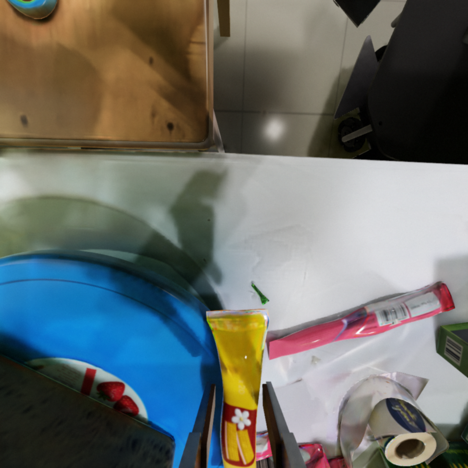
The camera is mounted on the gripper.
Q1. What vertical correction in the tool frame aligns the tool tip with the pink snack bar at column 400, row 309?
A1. 44mm up

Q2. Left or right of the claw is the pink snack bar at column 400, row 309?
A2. right

